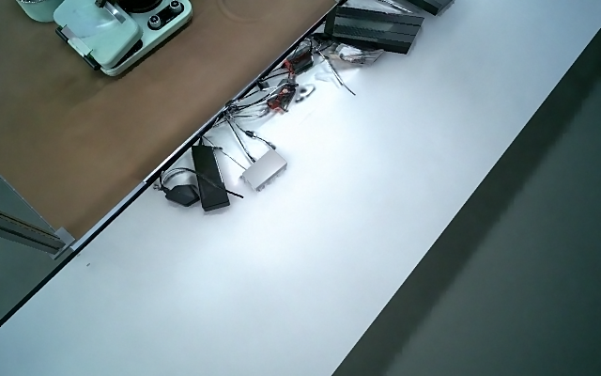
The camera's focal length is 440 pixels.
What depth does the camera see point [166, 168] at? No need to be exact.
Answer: Somewhere near 1.3m.
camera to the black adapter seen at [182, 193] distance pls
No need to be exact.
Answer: 1.3m from the camera.
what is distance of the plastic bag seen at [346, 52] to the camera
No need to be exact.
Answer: 1.5m.
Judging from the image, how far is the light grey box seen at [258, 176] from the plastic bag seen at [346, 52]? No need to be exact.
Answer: Roughly 0.5m in a straight line.
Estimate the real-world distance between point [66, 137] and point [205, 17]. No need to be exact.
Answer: That's roughly 0.6m.
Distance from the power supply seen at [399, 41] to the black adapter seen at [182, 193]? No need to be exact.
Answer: Roughly 0.9m.
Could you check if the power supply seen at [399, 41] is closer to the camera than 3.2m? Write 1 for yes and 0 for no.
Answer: 1
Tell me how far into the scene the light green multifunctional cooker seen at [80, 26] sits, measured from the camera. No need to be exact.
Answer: Somewhere near 1.3m.
